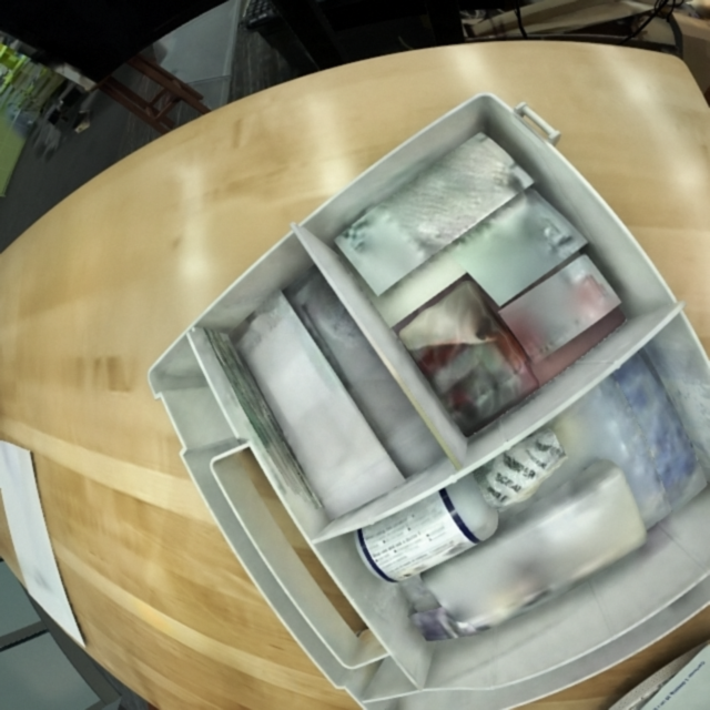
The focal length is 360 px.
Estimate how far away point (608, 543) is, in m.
0.108
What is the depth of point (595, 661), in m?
0.090
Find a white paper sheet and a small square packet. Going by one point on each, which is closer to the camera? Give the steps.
White paper sheet: pixel (44, 570), depth ≈ 30.3 cm
Small square packet: pixel (447, 353), depth ≈ 13.7 cm
Compare the depths: 13.7 < 30.3
Closer to the camera: small square packet
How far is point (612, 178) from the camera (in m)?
0.128
